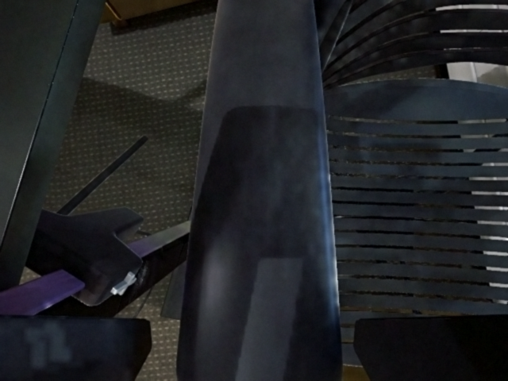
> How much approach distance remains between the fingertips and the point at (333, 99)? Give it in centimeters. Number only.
30.1
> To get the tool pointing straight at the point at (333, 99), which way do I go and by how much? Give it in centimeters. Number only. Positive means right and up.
(+13.9, +16.6)
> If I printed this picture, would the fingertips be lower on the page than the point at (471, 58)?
yes
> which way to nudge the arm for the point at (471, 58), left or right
right
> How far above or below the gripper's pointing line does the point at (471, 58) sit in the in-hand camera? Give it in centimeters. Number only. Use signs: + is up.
+19.8
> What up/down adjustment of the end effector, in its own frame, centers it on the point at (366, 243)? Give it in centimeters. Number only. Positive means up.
-8.4
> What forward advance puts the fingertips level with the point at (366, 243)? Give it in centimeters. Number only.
27.1
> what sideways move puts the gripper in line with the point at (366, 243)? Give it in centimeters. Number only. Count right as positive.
+20.0
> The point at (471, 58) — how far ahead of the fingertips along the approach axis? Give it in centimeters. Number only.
22.9
